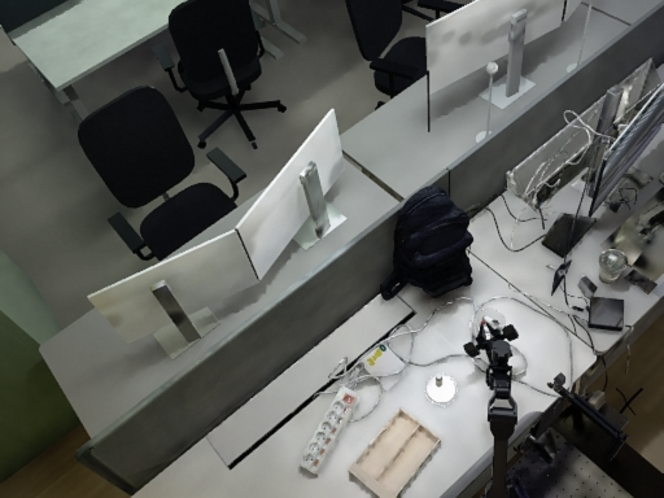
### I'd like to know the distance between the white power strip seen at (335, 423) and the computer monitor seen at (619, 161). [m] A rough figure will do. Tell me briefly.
Straight line: 1.4 meters.

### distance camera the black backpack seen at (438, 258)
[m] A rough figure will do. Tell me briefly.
2.3 meters or so.

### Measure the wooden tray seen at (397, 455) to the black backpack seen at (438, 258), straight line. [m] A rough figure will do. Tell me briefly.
~0.7 meters

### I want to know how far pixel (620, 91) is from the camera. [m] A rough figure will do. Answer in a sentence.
The depth is 2.4 meters.

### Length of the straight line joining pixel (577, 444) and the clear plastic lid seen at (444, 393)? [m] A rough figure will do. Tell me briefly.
Best guess: 0.5 meters.

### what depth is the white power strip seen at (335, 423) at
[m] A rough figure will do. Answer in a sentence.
I'd say 2.3 meters.

